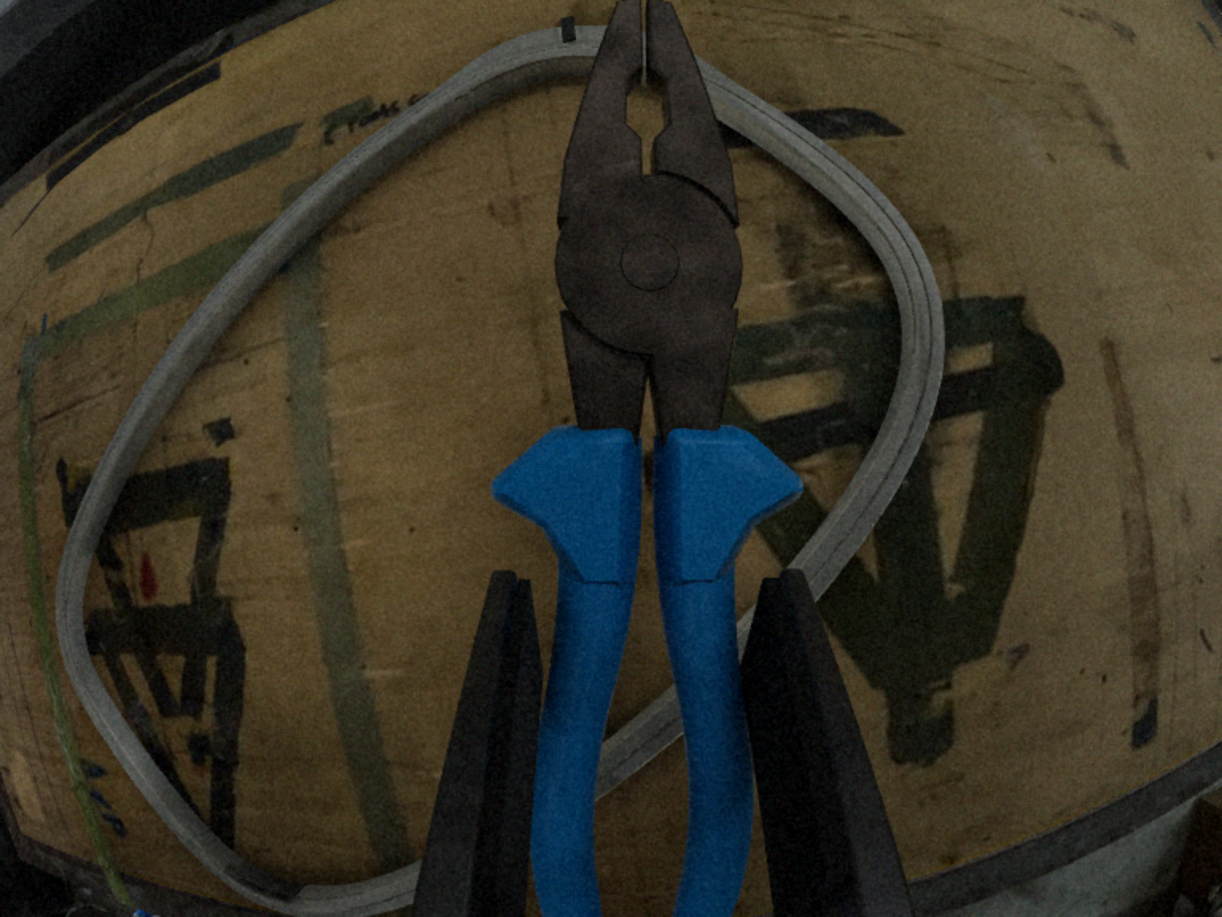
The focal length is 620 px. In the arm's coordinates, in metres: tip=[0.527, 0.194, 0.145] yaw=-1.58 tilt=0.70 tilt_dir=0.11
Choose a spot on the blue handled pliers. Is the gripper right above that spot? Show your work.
Blue handled pliers: pixel (654, 296)
Where the gripper would land: (656, 581)
Gap right in the image ≈ 0.002 m
Gap up in the image ≈ 0.055 m
Image right, in the arm's axes = (cos(yaw), sin(yaw)) = (cos(-1.58), sin(-1.58)) = (-0.009, -1.000)
Image up, in the arm's axes = (-sin(yaw), cos(yaw)) = (1.000, -0.009)
Move = gap right × image right + gap up × image up = 0.002 × (-0.009, -1.000) + 0.055 × (1.000, -0.009) = (0.055, -0.002) m
New position = tip + move = (0.527, 0.194) + (0.055, -0.002) = (0.582, 0.192) m
Distance to move = √(0.055² + (-0.002)²) = 0.055 m
Lined up (within 0.02 m)? 0.055 ≥ 0.02, so no
